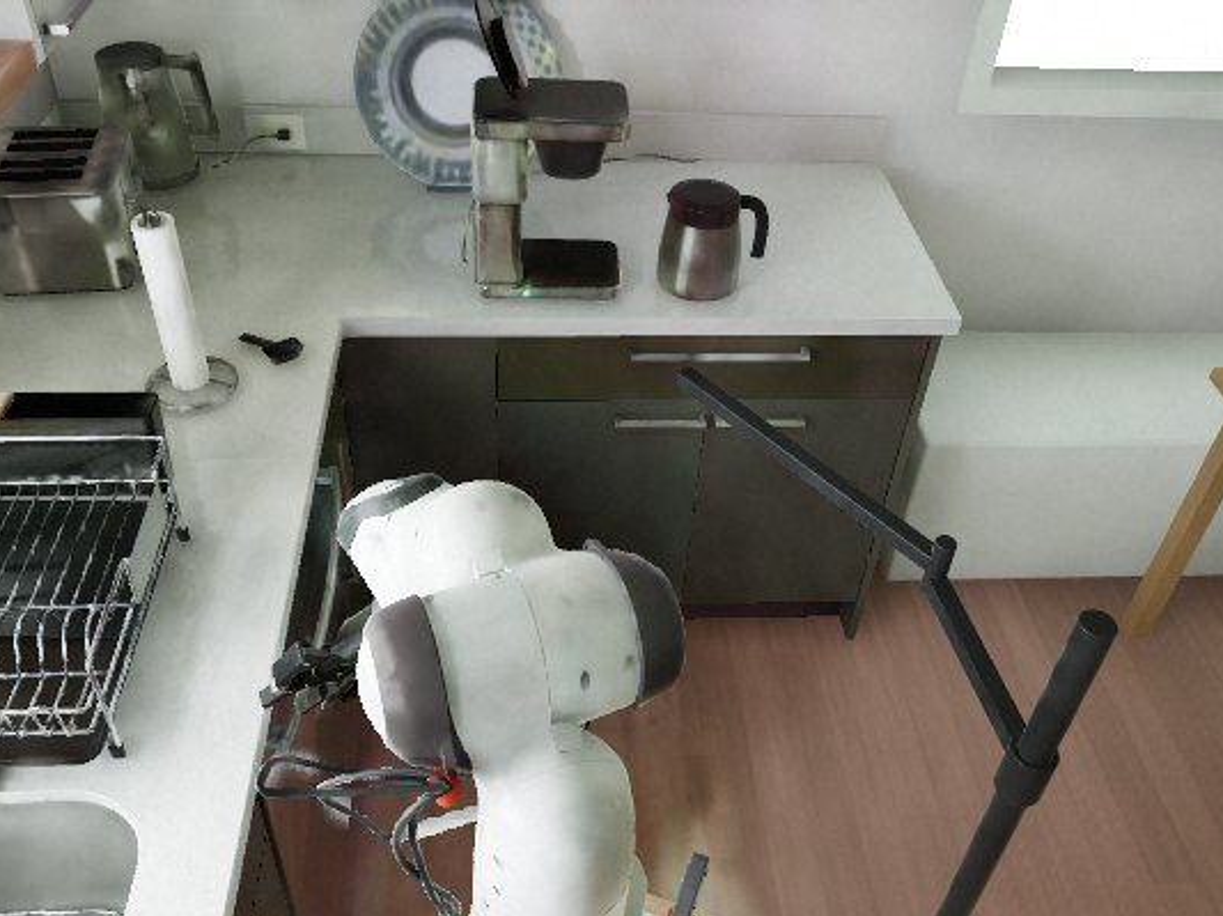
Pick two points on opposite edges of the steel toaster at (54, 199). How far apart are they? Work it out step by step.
Actual size: about 31.1 cm
Edges: (51, 126), (59, 293)
Apparent size = sqrt((59 - 51)^2 + (293 - 126)^2) = 167 px
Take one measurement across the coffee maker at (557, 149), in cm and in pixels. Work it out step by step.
Actual size: about 22.7 cm
Edges: (470, 148), (605, 151)
Apparent size = sqrt((605 - 470)^2 + (151 - 148)^2) = 135 px
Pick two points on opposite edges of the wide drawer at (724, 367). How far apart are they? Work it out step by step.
Actual size: about 79.8 cm
Edges: (497, 367), (919, 367)
Apparent size = 919 - 497 = 422 px
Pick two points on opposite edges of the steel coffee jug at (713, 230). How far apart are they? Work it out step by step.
Actual size: about 21.7 cm
Edges: (704, 302), (721, 181)
Apparent size = sqrt((721 - 704)^2 + (302 - 181)^2) = 122 px
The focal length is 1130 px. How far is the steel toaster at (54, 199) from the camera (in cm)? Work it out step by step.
Distance = focal length * actual size / apparent size = 1130 * 31.1 / 167 = 210.4 cm
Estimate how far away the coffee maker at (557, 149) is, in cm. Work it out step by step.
Distance = focal length * actual size / apparent size = 1130 * 22.7 / 135 = 190.0 cm
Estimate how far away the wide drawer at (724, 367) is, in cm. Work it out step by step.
Distance = focal length * actual size / apparent size = 1130 * 79.8 / 422 = 213.7 cm
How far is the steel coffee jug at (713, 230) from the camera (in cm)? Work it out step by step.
Distance = focal length * actual size / apparent size = 1130 * 21.7 / 122 = 201.0 cm
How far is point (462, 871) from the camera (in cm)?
217.9
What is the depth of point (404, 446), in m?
2.19
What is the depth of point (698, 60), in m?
2.38
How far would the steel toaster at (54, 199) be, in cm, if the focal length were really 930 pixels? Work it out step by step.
Distance = focal length * actual size / apparent size = 930 * 31.1 / 167 = 173.2 cm
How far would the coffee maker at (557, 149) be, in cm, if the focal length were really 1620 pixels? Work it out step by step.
Distance = focal length * actual size / apparent size = 1620 * 22.7 / 135 = 272.4 cm
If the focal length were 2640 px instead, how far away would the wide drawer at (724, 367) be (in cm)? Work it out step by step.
Distance = focal length * actual size / apparent size = 2640 * 79.8 / 422 = 499.2 cm
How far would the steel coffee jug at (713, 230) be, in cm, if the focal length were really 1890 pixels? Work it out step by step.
Distance = focal length * actual size / apparent size = 1890 * 21.7 / 122 = 336.2 cm
